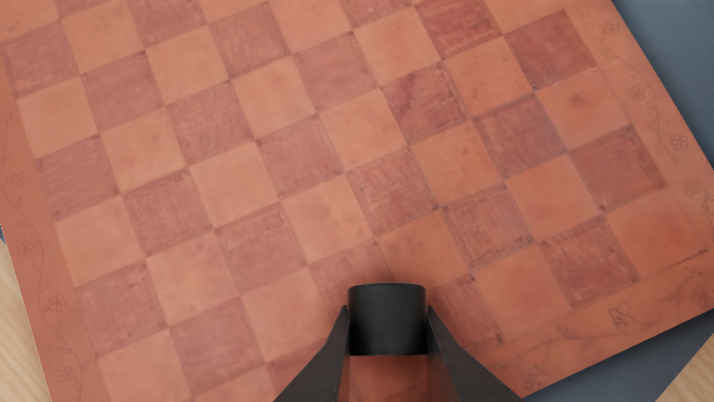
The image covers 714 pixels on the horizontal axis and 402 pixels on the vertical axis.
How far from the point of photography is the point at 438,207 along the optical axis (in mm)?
211

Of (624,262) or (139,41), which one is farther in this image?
(139,41)

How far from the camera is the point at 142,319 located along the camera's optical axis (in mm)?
203

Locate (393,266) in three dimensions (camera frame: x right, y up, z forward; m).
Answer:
(0.015, -0.026, 0.206)

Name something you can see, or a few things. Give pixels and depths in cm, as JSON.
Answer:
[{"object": "black cylinder", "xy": [398, 331], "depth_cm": 17.0}]

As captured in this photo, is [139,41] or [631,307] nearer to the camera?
[631,307]

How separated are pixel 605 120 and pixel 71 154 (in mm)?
226

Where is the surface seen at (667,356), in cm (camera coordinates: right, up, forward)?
(12.1, -6.1, 20.0)

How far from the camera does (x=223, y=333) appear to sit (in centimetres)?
20.2

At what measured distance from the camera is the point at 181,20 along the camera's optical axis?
230 millimetres

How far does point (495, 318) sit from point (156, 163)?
0.501 feet

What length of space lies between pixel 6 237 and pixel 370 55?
17.0 centimetres

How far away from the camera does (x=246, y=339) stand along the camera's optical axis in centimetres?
20.1

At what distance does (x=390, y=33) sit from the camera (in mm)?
227

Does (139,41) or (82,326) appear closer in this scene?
(82,326)

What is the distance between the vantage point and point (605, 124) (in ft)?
0.707

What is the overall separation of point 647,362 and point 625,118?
9.9 centimetres

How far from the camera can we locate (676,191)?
8.23 inches
